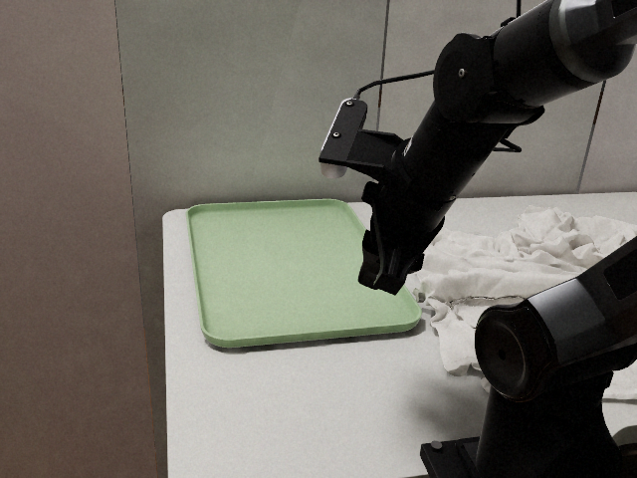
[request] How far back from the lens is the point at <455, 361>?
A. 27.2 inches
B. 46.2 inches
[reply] A. 27.2 inches
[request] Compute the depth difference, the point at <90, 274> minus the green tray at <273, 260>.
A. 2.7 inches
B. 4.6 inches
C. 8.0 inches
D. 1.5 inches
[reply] C. 8.0 inches
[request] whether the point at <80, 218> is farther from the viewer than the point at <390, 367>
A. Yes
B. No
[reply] A. Yes
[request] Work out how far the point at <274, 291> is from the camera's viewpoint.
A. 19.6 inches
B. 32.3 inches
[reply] B. 32.3 inches
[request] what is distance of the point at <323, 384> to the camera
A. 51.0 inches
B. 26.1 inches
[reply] B. 26.1 inches
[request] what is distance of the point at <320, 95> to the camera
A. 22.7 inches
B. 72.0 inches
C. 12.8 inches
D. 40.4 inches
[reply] D. 40.4 inches
